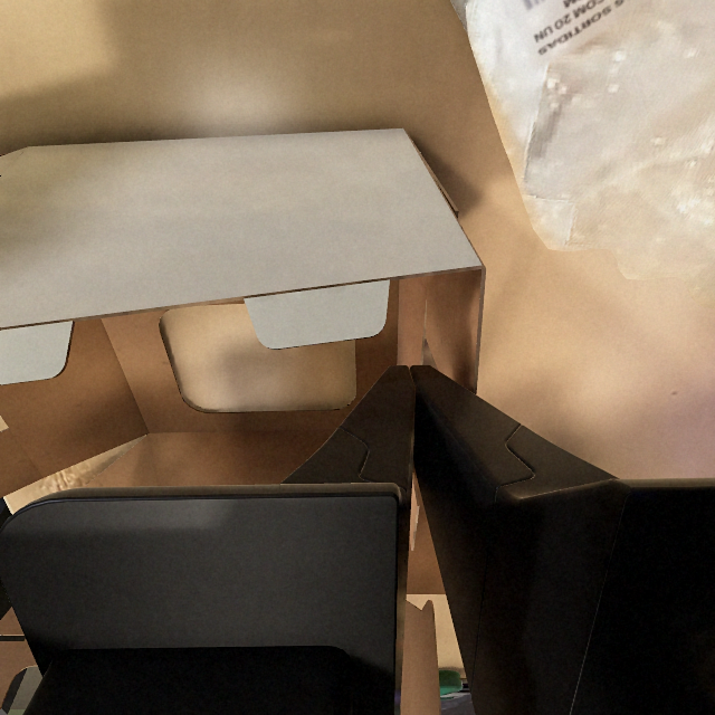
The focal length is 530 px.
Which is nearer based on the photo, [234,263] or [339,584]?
[339,584]

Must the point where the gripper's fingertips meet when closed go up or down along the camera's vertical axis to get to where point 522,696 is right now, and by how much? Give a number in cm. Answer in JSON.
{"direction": "down", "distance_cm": 2.9}

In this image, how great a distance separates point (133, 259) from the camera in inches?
3.72

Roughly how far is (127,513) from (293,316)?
0.049 m

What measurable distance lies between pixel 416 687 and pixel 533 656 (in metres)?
0.161

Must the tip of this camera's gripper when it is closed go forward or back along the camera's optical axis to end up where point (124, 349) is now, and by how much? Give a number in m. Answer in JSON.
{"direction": "forward", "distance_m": 0.077}

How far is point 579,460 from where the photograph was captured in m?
0.065

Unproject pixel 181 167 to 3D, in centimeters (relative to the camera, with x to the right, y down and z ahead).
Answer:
(-4.3, -4.6, 12.8)

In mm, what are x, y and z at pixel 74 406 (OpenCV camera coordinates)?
(-102, 18, 191)

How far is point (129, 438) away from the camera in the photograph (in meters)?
0.213

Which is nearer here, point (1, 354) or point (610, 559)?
point (610, 559)

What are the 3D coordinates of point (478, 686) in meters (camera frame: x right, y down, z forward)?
(0.016, 0.044, 0.071)

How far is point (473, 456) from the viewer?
6.7 centimetres

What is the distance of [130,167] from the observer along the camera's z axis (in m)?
0.129

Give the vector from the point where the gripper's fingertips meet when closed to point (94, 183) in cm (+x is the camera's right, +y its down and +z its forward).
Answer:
(-7.1, -4.7, 1.1)

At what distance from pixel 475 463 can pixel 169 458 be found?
0.183 m

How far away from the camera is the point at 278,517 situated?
0.036 metres

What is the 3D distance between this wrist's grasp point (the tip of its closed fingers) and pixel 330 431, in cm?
11.1

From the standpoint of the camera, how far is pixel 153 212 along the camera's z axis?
0.109 metres

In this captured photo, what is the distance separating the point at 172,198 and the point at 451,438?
8.0 cm

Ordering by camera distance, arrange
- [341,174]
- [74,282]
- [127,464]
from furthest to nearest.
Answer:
[127,464], [341,174], [74,282]

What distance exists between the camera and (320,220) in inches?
3.97

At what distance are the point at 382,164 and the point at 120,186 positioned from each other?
60 millimetres

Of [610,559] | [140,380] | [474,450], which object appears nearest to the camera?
[610,559]

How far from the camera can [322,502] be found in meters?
0.035

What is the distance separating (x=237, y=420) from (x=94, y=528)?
0.180 m

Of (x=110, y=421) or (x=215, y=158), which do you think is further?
(x=110, y=421)
